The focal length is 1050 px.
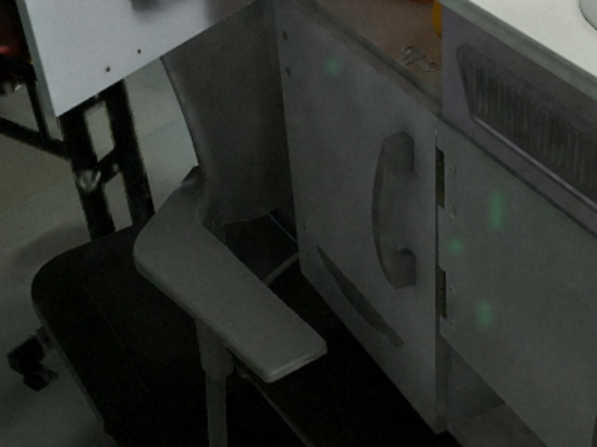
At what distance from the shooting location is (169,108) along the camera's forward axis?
7.627 feet

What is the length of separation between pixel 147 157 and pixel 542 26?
167.6 centimetres

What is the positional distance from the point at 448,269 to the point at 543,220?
0.471 ft

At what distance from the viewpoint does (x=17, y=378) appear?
165.9 cm

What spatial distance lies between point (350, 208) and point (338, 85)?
10.7cm

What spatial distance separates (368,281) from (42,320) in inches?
25.06

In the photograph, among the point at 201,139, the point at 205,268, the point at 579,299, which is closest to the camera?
the point at 579,299

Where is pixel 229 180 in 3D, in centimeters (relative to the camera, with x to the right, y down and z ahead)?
(-6.0, -3.8, 91.8)

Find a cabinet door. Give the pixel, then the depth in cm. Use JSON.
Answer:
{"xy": [343, 165], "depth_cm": 83.4}

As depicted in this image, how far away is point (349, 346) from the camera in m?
1.01

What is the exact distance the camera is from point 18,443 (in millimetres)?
1545

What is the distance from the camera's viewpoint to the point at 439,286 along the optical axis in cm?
73.7

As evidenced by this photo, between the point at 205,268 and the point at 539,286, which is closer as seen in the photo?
the point at 539,286

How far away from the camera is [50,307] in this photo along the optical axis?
1.36 m

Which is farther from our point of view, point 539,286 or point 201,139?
point 201,139

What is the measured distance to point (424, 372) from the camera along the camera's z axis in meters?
0.81

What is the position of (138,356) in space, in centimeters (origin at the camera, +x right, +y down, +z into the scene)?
(-19.5, 16.2, 127.0)

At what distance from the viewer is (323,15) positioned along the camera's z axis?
31.88 inches
